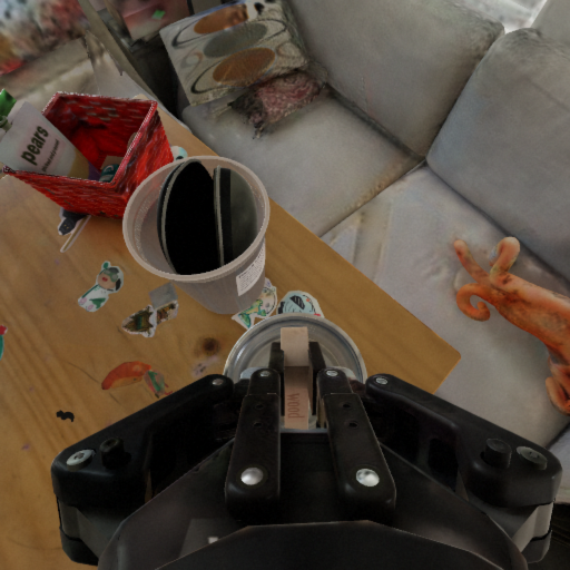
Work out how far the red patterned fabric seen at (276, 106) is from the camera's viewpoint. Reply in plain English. From the lens, the red patterned fabric seen at (276, 106) is about 117.1 centimetres away.
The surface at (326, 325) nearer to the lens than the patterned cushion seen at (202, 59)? Yes
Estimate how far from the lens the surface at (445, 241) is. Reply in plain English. The photo places the surface at (445, 241) at a depth of 100.4 centimetres.
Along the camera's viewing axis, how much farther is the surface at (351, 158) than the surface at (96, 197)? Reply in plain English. The distance from the camera to the surface at (351, 158) exceeds that to the surface at (96, 197) by 78.6 centimetres.
